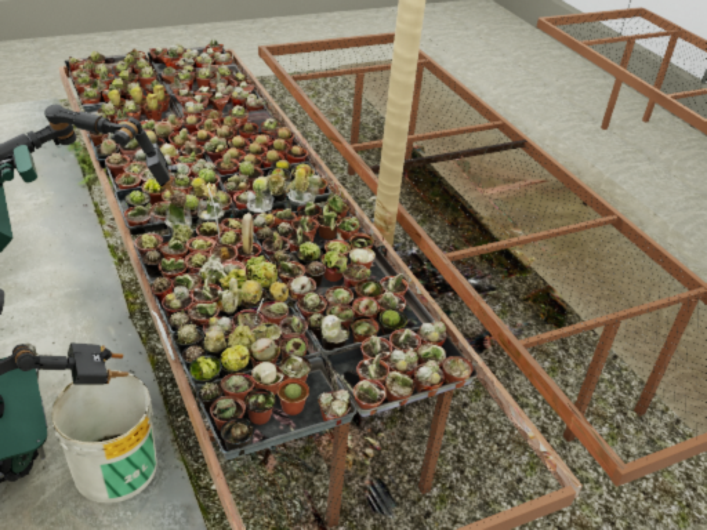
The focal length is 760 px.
Operator: What's the z-distance of the grafted cactus at pixel (177, 209) from the camera?
Robot: 287 cm
Operator: How far into the scene is the brown pot at pixel (178, 294), counting from the camera?
Robot: 255 cm
Operator: Pick the nearer of the spot at pixel (358, 349) and the spot at pixel (482, 431).
Robot: the spot at pixel (358, 349)
Operator: Check whether the white bucket at pixel (109, 457) lies at a greater depth than the spot at pixel (293, 77).
Robot: no
Operator: Would you say the spot at pixel (363, 384) is behind the spot at pixel (105, 493), depth-wise, from the camera's view?
Robot: no
Operator: what depth is the spot at pixel (66, 405) at
Robot: 277 cm
Operator: Please report the distance between the lens and the spot at pixel (343, 271).
Robot: 273 cm
Operator: what is distance between the brown pot at pixel (178, 294) and the grafted cactus at pixel (177, 209)
Robot: 45 cm
